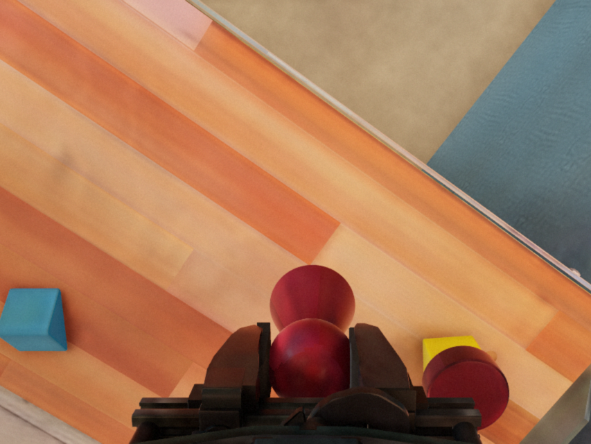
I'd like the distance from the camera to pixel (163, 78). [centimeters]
about 27.9 centimeters
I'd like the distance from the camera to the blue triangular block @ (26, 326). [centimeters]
about 29.5 centimeters
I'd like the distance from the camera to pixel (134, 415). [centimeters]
about 15.2 centimeters
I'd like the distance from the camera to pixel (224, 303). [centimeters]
about 30.7 centimeters
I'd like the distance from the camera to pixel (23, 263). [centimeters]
about 30.5 centimeters
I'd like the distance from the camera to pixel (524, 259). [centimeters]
about 29.4 centimeters
